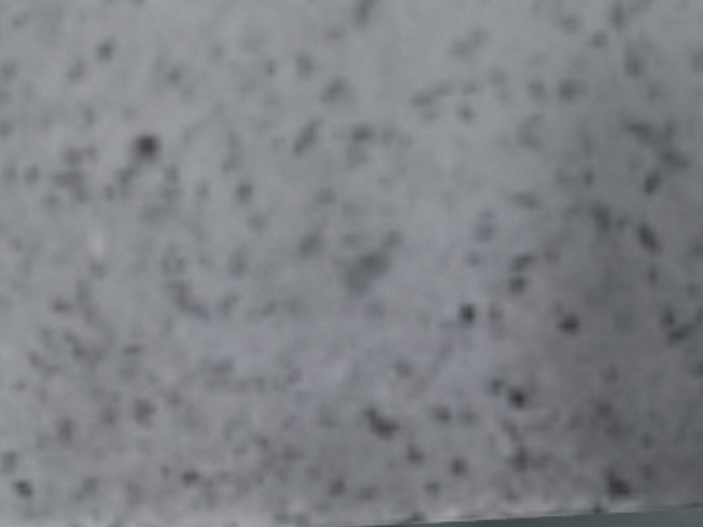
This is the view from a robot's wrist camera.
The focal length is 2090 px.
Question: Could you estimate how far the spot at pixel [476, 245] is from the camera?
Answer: ~0.239 meters.

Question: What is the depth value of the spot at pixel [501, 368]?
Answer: ~0.240 meters.

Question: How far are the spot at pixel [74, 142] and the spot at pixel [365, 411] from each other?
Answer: ~0.046 meters.

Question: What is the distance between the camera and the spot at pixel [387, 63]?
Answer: ~0.238 meters.

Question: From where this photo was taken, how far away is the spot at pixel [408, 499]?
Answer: ~0.241 meters.

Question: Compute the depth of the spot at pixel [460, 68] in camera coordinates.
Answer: ~0.238 meters.

